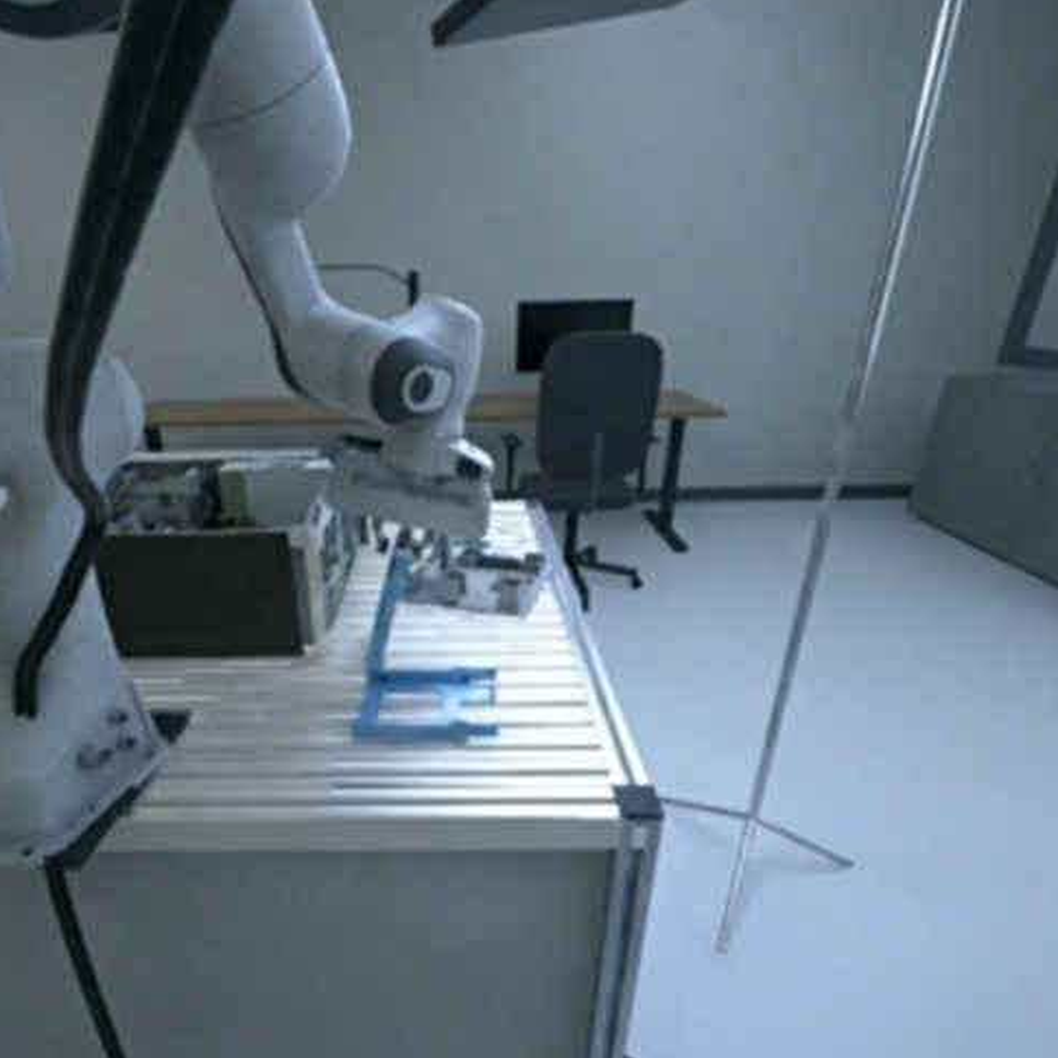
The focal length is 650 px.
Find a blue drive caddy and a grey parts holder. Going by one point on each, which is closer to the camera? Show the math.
Blue drive caddy: pixel (403, 543), depth ~ 80.5 cm
Grey parts holder: pixel (447, 573), depth ~ 100.4 cm
Compare the depths: 80.5 < 100.4
Closer: blue drive caddy
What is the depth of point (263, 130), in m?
0.418
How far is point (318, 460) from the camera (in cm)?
114.0
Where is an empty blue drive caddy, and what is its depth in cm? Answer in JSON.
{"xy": [455, 696], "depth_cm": 76.5}
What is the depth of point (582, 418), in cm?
248.2
